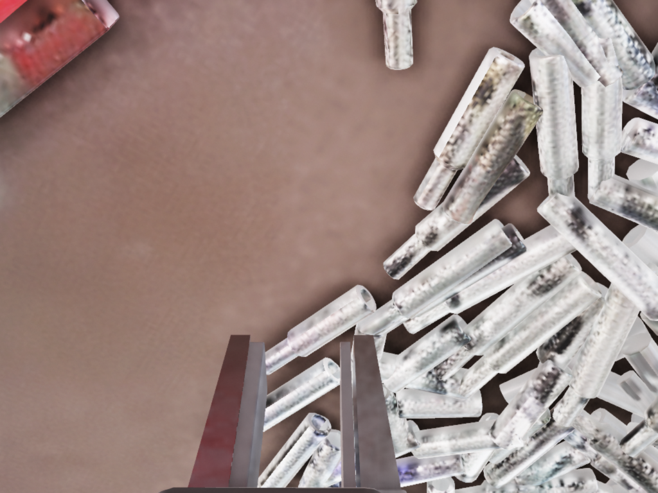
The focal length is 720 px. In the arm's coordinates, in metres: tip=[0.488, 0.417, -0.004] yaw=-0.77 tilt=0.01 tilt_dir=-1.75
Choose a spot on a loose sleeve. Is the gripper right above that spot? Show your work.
Loose sleeve: pixel (400, 42)
Spot straight below the gripper: (306, 242)
Error right in the picture ≈ 0.021 m
Error up in the picture ≈ 0.057 m
Picture right, in the arm's axes = (cos(yaw), sin(yaw)) = (cos(-0.77), sin(-0.77)) = (0.718, -0.696)
Picture up, in the arm's axes = (-sin(yaw), cos(yaw)) = (0.696, 0.718)
Move = error right × picture right + error up × picture up = 0.021 × (0.718, -0.696) + 0.057 × (0.696, 0.718) = (0.055, 0.026) m
Target = tip + move = (0.488, 0.417) + (0.055, 0.026) = (0.543, 0.443) m
Length of the move = √(0.055² + 0.026²) = 0.061 m
Lined up (within 0.02 m)? 0.061 ≥ 0.02, so no
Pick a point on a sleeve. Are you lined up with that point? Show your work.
Sleeve: pixel (421, 354)
Spot straight below the gripper: (306, 242)
Error right in the picture ≈ 0.033 m
Error up in the picture ≈ -0.032 m
Picture right, in the arm's axes = (cos(yaw), sin(yaw)) = (cos(-0.77), sin(-0.77)) = (0.718, -0.696)
Picture up, in the arm's axes = (-sin(yaw), cos(yaw)) = (0.696, 0.718)
Move = error right × picture right + error up × picture up = 0.033 × (0.718, -0.696) + (-0.032) × (0.696, 0.718) = (0.001, -0.046) m
Target = tip + move = (0.488, 0.417) + (0.001, -0.046) = (0.489, 0.371) m
Length of the move = √(0.001² + (-0.046)²) = 0.046 m
Lined up (within 0.02 m)? 0.046 ≥ 0.02, so no
